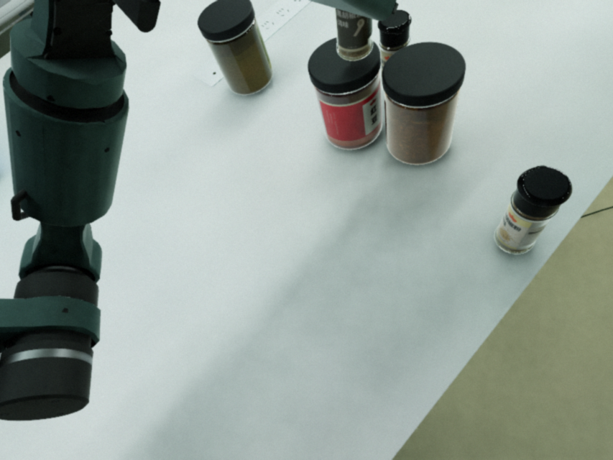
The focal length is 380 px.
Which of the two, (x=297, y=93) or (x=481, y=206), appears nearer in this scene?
(x=481, y=206)

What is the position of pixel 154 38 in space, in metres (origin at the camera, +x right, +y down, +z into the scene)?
(-0.322, -0.404, 0.784)

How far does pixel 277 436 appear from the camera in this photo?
1.252ft

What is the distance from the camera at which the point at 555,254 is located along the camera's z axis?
3.792 ft

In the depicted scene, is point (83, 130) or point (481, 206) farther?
point (481, 206)

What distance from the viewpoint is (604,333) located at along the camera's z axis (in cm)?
103.4

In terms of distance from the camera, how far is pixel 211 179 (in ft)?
1.85

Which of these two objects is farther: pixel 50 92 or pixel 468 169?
pixel 468 169

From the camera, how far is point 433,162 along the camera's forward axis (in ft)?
1.63

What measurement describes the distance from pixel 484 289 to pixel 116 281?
1.522 feet

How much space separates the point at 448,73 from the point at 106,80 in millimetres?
340

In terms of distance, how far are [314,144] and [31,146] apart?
39.9 centimetres

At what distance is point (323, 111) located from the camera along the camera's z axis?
48.7 cm

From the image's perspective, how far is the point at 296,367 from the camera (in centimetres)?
41.0

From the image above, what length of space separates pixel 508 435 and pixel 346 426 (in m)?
0.82

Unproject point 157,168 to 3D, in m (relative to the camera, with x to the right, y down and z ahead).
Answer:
(-0.242, -0.099, 0.599)

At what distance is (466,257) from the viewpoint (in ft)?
1.41
